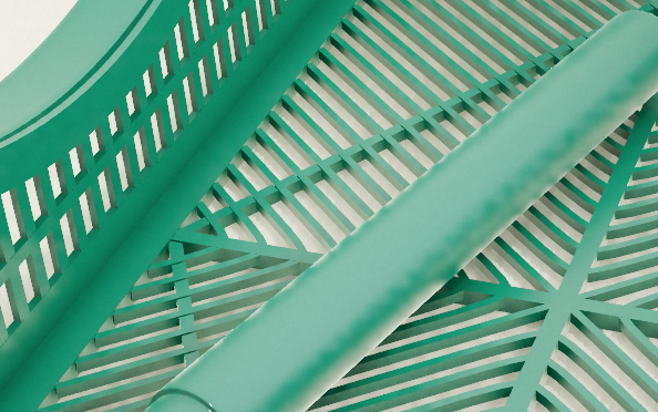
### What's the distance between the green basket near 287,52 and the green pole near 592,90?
The vector from the green basket near 287,52 to the green pole near 592,90 has a length of 9.6 centimeters.

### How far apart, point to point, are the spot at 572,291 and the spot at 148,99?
The Euclidean distance from the spot at 572,291 to the spot at 148,99 measures 10.5 centimeters.

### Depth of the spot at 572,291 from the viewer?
The spot at 572,291 lies at roughly 43.7 centimeters from the camera.

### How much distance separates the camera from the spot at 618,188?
The z-distance from the camera to the spot at 618,188 is 47.4 centimeters.

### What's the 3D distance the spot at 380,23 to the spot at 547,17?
The real-world distance between the spot at 380,23 and the spot at 547,17 is approximately 4.6 centimeters.

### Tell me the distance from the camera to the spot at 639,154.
Relative to the camera, the spot at 639,154 sits at a depth of 48.8 centimeters.

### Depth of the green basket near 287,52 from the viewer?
From the lens, the green basket near 287,52 is about 53.6 centimeters away.

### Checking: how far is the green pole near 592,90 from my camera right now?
The green pole near 592,90 is at a depth of 47.2 centimeters.

